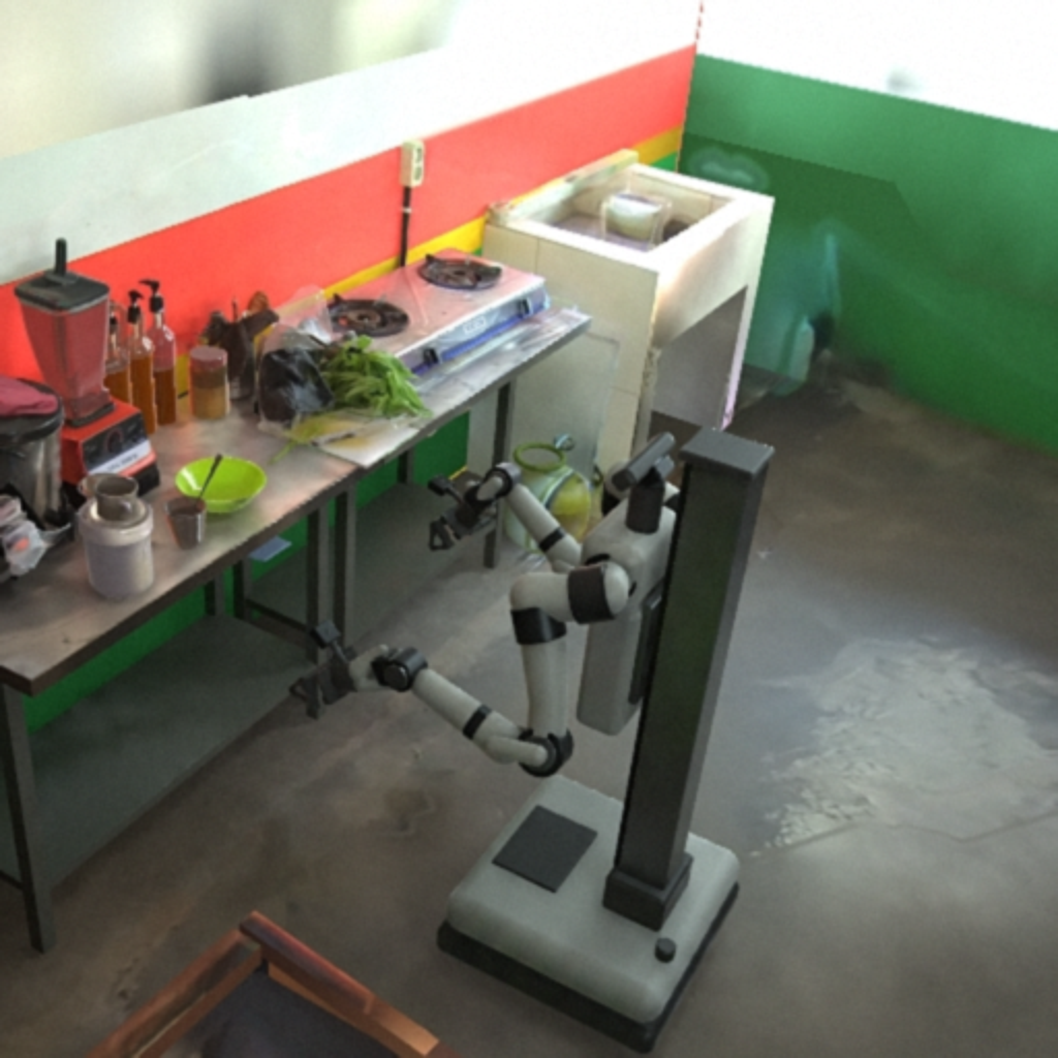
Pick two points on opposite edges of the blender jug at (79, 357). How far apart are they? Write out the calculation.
Actual span: about 16.9 cm
Edges: (35, 358), (127, 356)
Span in pixels = sqrt((127 - 35)^2 + (358 - 356)^2) = 92 px
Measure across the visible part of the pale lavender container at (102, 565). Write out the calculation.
Actual span: about 11.0 cm
Edges: (88, 568), (152, 564)
Span in pixels = sqrt((152 - 88)^2 + (568 - 564)^2) = 64 px
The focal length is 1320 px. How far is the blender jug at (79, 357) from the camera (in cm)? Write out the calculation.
Depth = focal length * actual span / span in pixels = 1320 * 16.9 / 92 = 242.5 cm
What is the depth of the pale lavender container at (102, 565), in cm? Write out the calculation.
Depth = focal length * actual span / span in pixels = 1320 * 11.0 / 64 = 226.9 cm
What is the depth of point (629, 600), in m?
2.247
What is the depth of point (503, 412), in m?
3.703
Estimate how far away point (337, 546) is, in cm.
317.7
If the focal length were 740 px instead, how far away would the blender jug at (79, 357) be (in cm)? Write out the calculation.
Depth = focal length * actual span / span in pixels = 740 * 16.9 / 92 = 135.9 cm
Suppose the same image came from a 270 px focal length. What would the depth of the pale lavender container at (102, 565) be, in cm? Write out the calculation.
Depth = focal length * actual span / span in pixels = 270 * 11.0 / 64 = 46.4 cm
